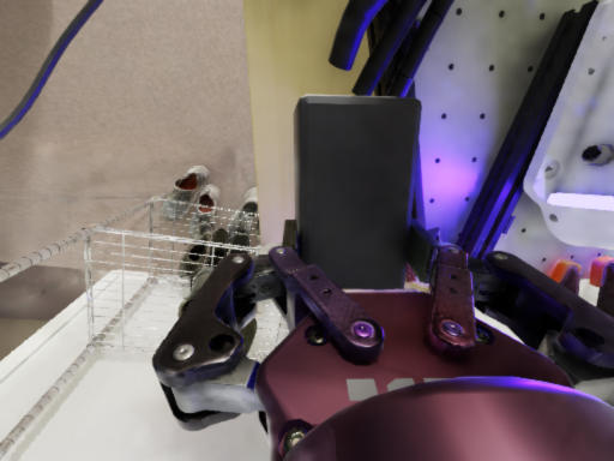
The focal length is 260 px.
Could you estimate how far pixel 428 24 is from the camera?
0.18m

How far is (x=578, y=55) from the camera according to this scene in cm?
21.2

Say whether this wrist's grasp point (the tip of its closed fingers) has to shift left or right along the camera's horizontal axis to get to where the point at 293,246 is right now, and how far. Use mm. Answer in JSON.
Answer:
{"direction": "left", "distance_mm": 33}

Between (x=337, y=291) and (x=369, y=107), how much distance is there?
0.305 ft

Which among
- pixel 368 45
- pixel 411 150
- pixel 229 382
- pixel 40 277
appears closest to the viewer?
pixel 229 382

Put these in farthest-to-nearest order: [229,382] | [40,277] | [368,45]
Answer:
[40,277] > [368,45] > [229,382]

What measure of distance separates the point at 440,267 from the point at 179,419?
0.10m

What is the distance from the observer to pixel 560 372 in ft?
0.23

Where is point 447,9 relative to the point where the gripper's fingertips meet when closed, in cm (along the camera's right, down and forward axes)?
(7.1, -15.3, 0.9)

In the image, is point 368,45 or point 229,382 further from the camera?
point 368,45

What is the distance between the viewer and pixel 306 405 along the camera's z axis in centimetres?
6.1

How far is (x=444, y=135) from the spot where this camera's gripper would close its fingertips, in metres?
0.16

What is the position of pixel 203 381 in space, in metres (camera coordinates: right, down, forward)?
(-0.028, 0.040, 0.071)

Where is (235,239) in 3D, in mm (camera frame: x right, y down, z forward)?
(-315, 40, 1166)

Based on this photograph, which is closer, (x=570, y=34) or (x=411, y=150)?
(x=411, y=150)

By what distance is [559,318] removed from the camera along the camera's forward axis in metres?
0.09

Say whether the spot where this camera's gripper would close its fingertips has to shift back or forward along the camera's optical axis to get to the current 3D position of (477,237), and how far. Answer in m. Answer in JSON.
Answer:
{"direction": "forward", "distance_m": 0.096}

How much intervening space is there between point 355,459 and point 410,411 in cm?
1.0

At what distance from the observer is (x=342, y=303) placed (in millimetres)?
84

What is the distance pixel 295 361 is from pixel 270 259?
0.05 meters

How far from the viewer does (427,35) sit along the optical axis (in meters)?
0.19

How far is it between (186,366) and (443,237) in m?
0.29

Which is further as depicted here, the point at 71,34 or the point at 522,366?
the point at 71,34

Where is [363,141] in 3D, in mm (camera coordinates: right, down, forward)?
(29, -45, 133)

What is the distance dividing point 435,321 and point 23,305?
1959 millimetres

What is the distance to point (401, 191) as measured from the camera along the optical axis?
0.14 m

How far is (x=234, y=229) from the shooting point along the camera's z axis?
129.0 cm
